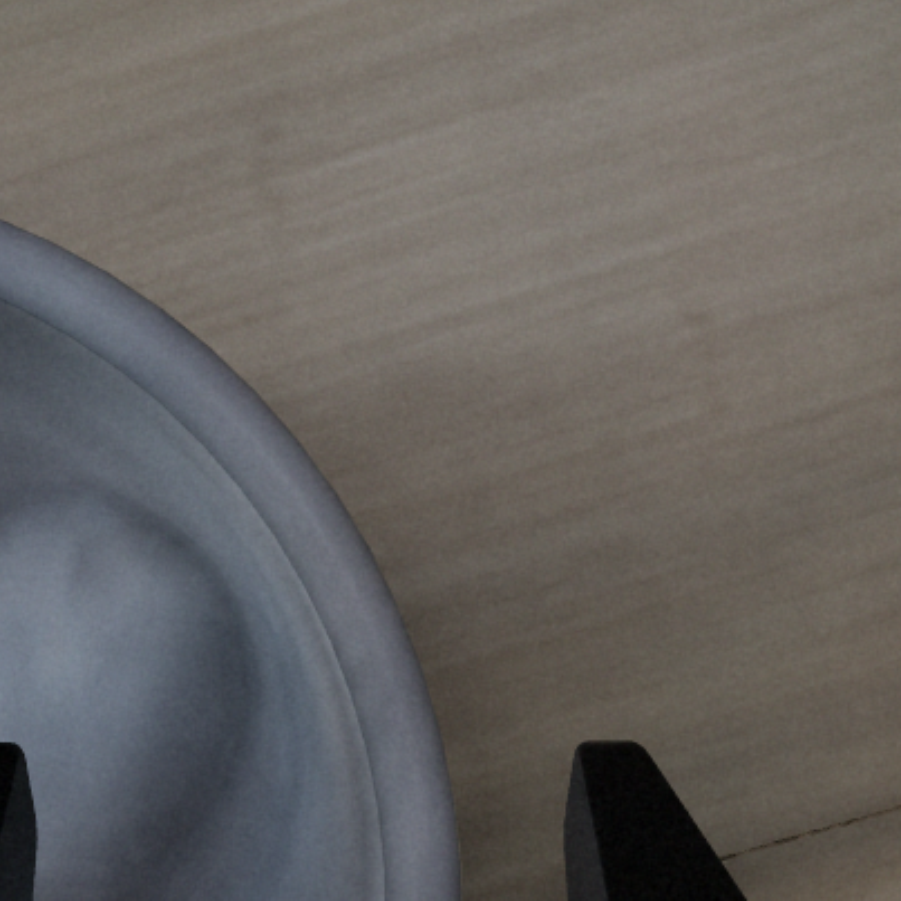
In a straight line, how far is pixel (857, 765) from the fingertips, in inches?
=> 5.6
